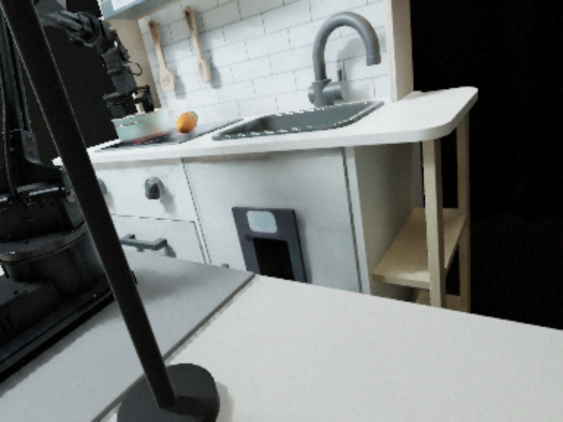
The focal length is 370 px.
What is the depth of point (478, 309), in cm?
89.4
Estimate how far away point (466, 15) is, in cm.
110.1
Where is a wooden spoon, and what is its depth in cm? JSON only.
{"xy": [205, 66], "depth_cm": 79.2}
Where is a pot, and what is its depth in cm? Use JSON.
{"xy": [148, 125], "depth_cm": 74.8}
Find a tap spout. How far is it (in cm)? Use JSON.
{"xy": [371, 59], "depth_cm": 55.2}
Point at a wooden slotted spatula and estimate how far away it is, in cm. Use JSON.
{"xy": [170, 82], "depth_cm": 87.0}
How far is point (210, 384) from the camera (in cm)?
26.4
